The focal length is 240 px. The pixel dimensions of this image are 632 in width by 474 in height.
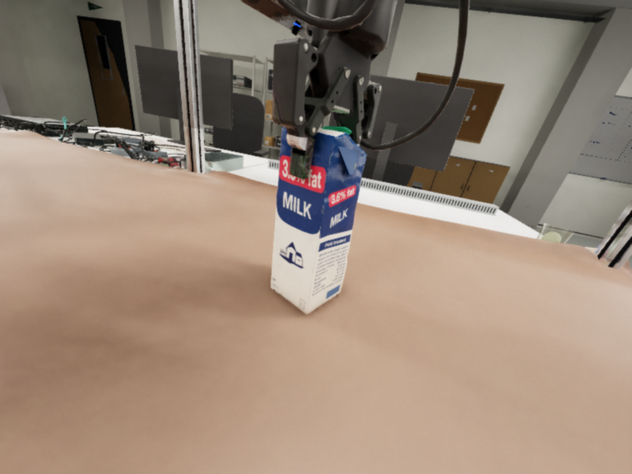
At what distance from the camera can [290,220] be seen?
0.891 feet

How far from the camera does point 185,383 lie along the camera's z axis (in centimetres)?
20.1

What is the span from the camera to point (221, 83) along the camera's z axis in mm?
1316

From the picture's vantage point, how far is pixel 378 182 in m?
1.115

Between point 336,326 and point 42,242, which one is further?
point 42,242

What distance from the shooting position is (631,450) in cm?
21.0

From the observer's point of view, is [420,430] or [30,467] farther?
[420,430]

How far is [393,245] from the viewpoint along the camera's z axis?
21.16 inches

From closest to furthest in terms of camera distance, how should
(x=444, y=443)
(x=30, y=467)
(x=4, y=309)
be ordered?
(x=30, y=467), (x=444, y=443), (x=4, y=309)

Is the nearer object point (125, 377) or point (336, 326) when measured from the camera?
point (125, 377)

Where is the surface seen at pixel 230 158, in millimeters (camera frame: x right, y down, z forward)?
(-354, -326, 984)

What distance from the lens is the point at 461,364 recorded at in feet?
0.869

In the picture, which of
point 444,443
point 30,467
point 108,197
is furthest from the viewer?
point 108,197

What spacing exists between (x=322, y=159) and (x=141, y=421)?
251 millimetres

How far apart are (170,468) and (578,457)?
1.044ft

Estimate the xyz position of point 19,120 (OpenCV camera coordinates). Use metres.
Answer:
(-1.292, -0.507, 1.032)

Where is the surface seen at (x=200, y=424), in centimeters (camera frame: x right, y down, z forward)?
(-8.6, 13.9, 17.6)

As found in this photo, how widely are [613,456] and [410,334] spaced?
0.586ft

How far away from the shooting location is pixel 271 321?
0.911 feet

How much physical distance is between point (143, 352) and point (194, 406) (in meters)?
0.076

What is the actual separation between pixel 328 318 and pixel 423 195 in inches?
37.95

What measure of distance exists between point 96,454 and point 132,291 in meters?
0.170

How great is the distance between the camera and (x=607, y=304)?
45.1 cm
